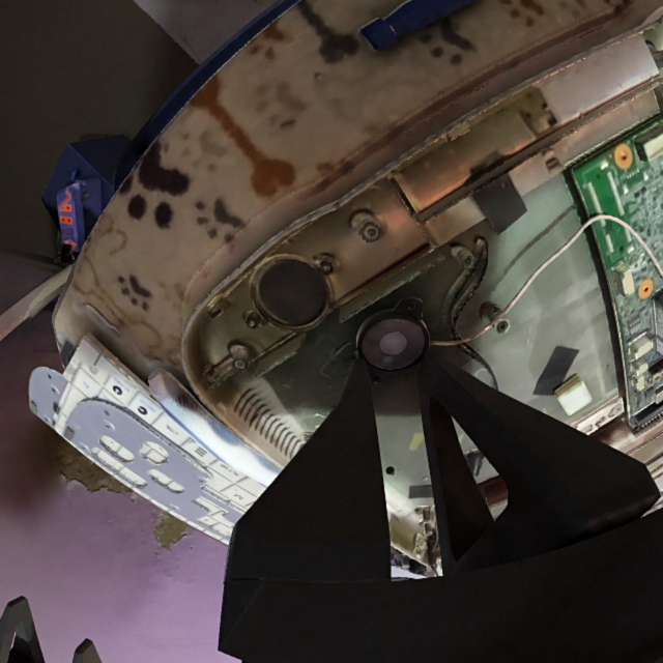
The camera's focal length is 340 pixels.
- grip width for the round black speaker near (377, 340): 22 mm
- spatial distance the grey plate near (114, 421) to the screwdriver near (411, 15): 190 mm
